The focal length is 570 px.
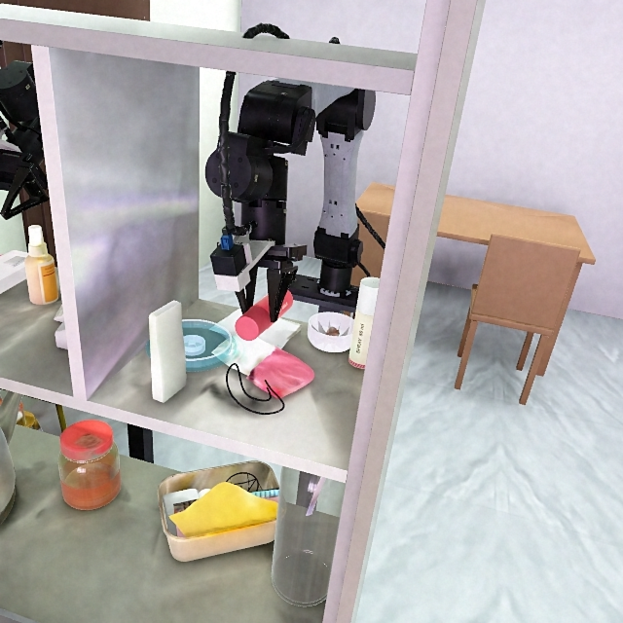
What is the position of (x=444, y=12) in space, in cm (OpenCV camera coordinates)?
(8.9, -20.0, 37.8)

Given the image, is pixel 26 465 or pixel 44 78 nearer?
pixel 44 78

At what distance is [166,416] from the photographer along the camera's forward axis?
0.62 meters

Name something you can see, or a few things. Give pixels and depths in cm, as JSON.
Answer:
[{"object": "translucent teal lid", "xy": [209, 334], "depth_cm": 77.1}, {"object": "jar", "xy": [90, 490], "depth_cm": 97.0}, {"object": "white slab", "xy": [170, 373], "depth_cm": 63.2}]

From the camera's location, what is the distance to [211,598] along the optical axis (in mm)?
869

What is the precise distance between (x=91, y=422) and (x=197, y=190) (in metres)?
0.48

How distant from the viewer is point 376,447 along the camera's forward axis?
1.685 ft

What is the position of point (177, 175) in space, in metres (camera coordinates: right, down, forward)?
(-0.171, -0.173, 0.723)

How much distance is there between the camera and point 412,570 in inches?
78.75

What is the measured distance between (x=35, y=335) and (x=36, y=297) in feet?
0.28

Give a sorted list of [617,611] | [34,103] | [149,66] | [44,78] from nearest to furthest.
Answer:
[44,78] → [149,66] → [34,103] → [617,611]

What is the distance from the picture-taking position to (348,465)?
0.57 metres

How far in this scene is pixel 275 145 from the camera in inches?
25.68

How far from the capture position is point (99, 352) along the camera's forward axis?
634 millimetres

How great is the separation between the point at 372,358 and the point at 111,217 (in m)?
0.32

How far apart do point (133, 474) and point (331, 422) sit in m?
0.60

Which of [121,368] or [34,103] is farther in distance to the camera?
[34,103]

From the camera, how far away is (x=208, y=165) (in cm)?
62.1
